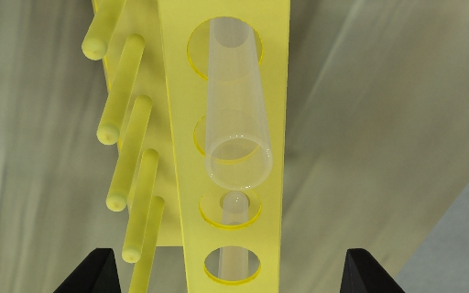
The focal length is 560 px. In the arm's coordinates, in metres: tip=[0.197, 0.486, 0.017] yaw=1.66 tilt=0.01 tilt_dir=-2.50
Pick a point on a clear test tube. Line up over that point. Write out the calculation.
Clear test tube: pixel (230, 120)
Spot straight below the gripper: (231, 179)
Gap right in the image ≈ 0.000 m
Gap up in the image ≈ 0.013 m
Image right, in the arm's axes = (cos(yaw), sin(yaw)) = (cos(1.66), sin(1.66)) = (-0.089, 0.996)
Image up, in the arm's axes = (-sin(yaw), cos(yaw)) = (-0.996, -0.089)
Move = gap right · image right + gap up · image up = 0.000 · (-0.089, 0.996) + 0.013 · (-0.996, -0.089) = (-0.013, -0.001) m
Goal = tip + move = (0.197, 0.486) + (-0.013, -0.001) = (0.184, 0.485) m
Distance to move = √((-0.013)² + (-0.001)²) = 0.013 m
Lined up before the move (within 0.02 m)? 0.013 < 0.02, so yes
